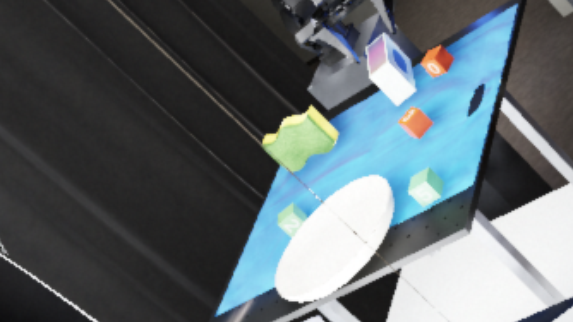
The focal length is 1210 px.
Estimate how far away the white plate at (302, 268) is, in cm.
156.7
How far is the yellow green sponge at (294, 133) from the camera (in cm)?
189.8
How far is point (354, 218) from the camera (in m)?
1.613
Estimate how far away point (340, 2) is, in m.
1.888
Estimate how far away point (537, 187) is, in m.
2.325
